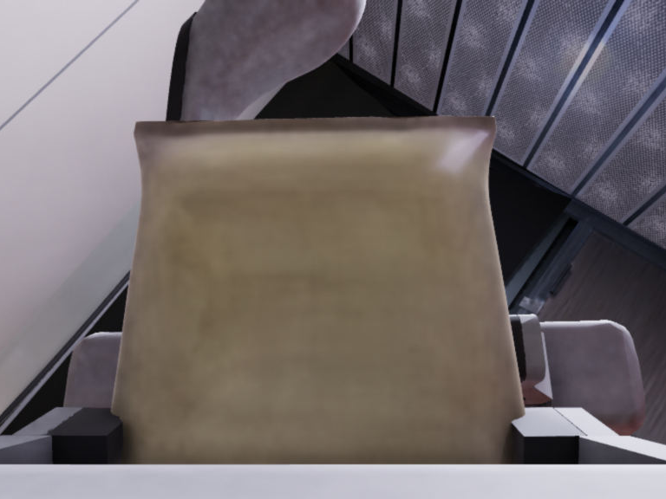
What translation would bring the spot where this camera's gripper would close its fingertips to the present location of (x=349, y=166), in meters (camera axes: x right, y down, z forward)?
(0.006, -0.052, 0.006)

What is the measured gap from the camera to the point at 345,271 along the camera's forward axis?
4.11 inches

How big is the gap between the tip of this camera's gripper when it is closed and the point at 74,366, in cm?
13.4

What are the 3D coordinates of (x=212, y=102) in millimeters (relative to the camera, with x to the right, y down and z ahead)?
(-82, -99, 402)

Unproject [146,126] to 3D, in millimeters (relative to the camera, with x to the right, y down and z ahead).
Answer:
(-40, -27, 129)

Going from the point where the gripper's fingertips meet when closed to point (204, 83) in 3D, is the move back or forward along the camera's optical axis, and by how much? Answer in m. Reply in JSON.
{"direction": "forward", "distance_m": 0.290}

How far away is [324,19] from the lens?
0.414 meters

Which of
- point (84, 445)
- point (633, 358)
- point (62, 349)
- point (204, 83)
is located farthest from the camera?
point (62, 349)

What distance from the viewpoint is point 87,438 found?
9.0 centimetres

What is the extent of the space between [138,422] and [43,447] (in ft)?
0.047

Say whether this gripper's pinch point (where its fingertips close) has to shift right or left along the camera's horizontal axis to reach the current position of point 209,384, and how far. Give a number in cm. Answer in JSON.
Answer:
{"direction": "left", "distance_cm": 1.8}

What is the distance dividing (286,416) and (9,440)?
0.133ft

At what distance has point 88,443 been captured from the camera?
0.090 m

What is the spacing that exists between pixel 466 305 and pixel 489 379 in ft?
0.043

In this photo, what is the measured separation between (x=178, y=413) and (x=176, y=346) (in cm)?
1.1

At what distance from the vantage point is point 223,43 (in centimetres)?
39.9

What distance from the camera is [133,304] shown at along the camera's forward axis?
0.107m

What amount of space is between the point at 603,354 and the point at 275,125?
139 mm

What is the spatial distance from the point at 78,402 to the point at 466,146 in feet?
0.518

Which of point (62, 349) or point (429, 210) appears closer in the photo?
point (429, 210)

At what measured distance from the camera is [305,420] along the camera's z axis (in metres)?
0.095

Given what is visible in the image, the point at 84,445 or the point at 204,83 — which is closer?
the point at 84,445

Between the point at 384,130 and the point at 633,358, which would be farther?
the point at 633,358

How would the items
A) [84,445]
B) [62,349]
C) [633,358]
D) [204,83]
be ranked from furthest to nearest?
[62,349]
[204,83]
[633,358]
[84,445]

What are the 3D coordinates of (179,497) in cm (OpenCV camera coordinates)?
(-1.3, 2.0, 4.8)

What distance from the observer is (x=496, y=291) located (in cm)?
10.6

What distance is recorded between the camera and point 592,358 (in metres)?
0.197
